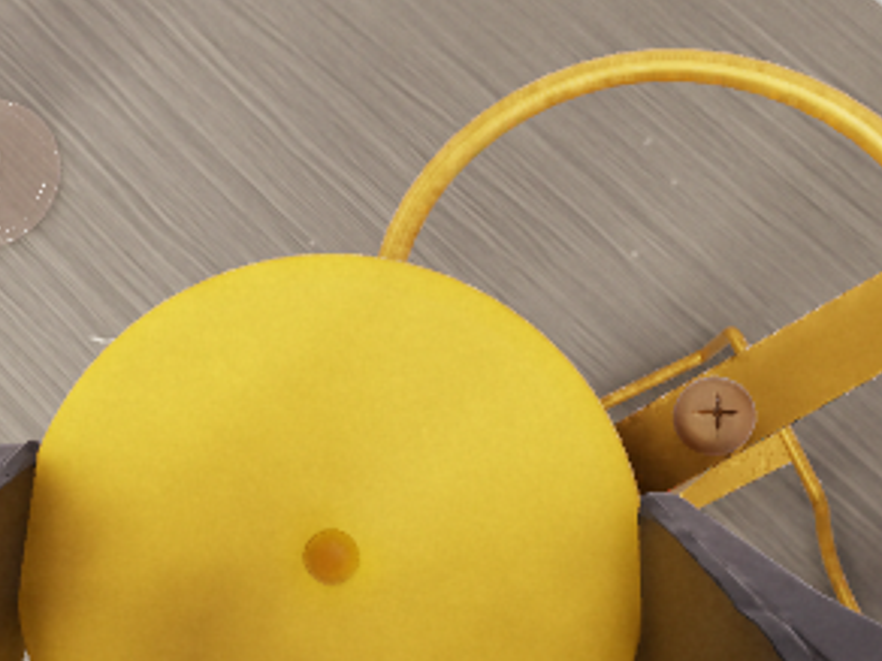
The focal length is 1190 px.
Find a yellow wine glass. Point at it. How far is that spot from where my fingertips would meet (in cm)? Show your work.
Where the fingertips would meet: at (336, 465), depth ≈ 14.6 cm
Yellow wine glass: at (382, 617), depth ≈ 14.5 cm
Forward = object depth - fingertip depth = 14.5 - 14.6 = -0.1 cm
Right of the fingertips ≈ 0.6 cm
Down from the fingertips ≈ 1.8 cm
Distance = √(forward² + right² + down²) = √((-0.1)² + 0.6² + 1.8²) = 1.9 cm
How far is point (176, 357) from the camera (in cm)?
14.8
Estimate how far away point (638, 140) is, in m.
0.504
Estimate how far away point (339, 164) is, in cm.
52.1
